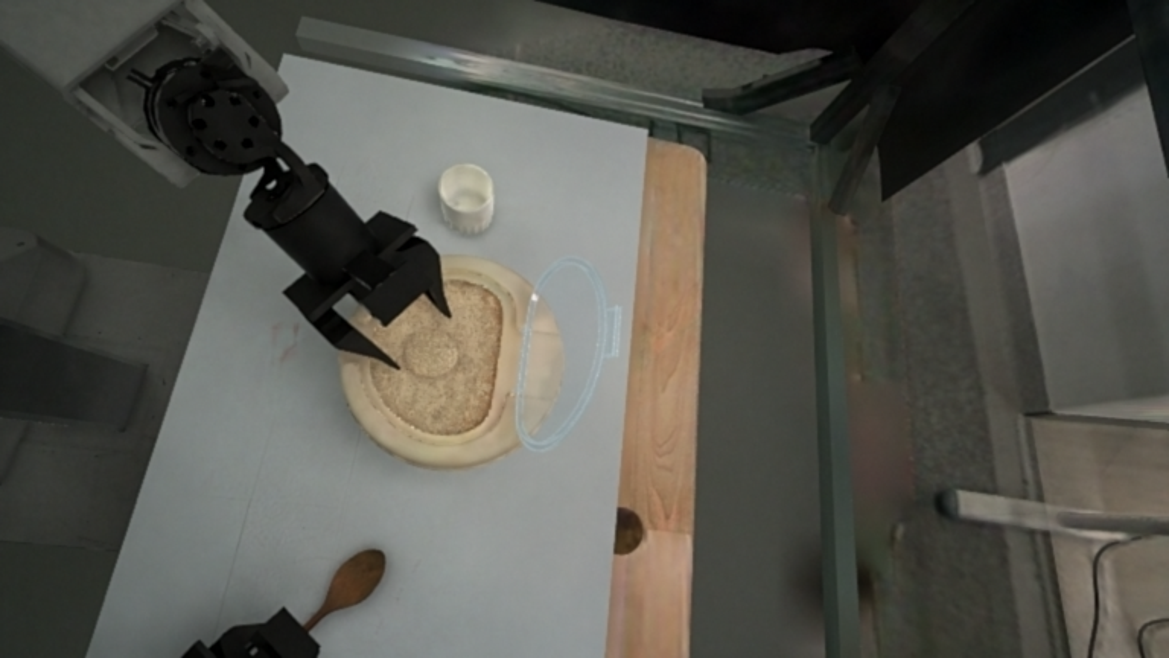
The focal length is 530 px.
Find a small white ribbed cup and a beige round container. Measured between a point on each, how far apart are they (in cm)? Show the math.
Small white ribbed cup: at (457, 200), depth ≈ 67.8 cm
Beige round container: at (556, 329), depth ≈ 44.9 cm
Gap across the image ≈ 21.7 cm
Depth gap = 67.8 - 44.9 = 22.9 cm
Total distance = sqrt(gap across the image^2 + depth gap^2) = sqrt(21.7^2 + 22.9^2) = 31.5 cm
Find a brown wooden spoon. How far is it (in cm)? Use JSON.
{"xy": [350, 579], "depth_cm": 54.6}
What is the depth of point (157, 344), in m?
0.961
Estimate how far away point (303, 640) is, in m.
0.394
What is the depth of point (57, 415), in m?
0.769
